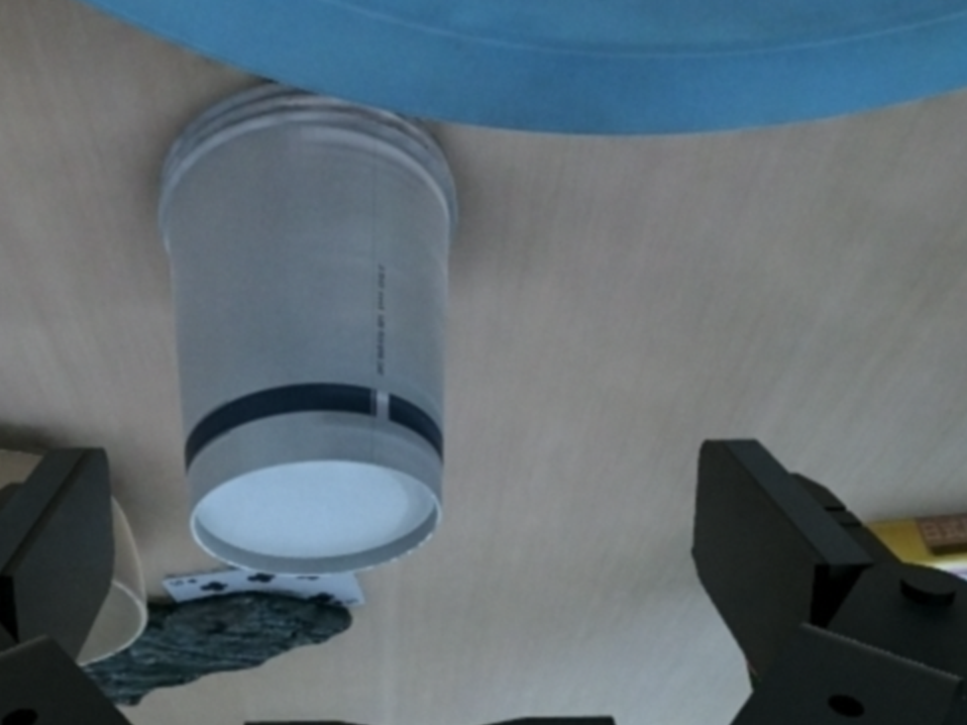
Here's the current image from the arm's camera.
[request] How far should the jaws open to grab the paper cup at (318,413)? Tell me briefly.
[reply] I'd say 61 mm.
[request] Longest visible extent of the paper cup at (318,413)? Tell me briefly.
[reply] My estimate is 110 mm.
